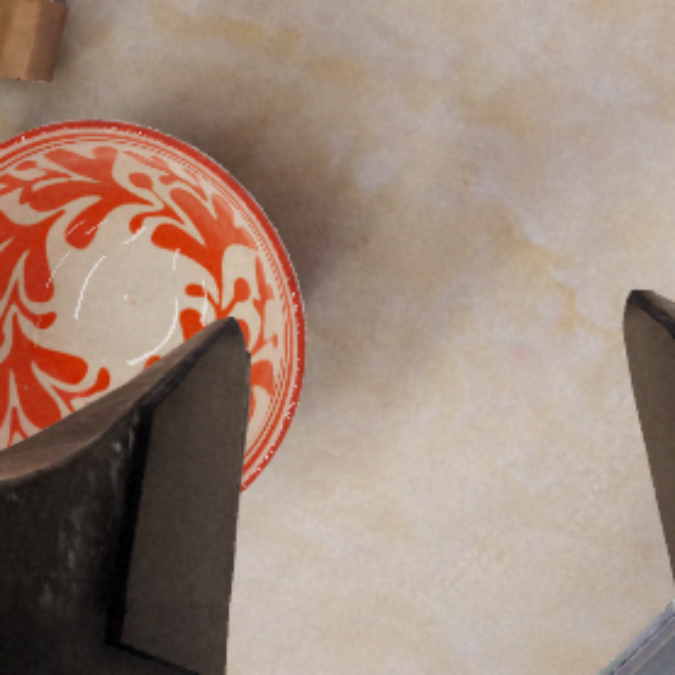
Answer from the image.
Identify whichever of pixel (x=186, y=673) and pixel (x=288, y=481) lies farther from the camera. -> pixel (x=288, y=481)
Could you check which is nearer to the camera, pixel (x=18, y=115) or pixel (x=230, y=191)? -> pixel (x=230, y=191)
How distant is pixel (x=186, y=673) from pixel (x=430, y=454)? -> ~17.6 cm
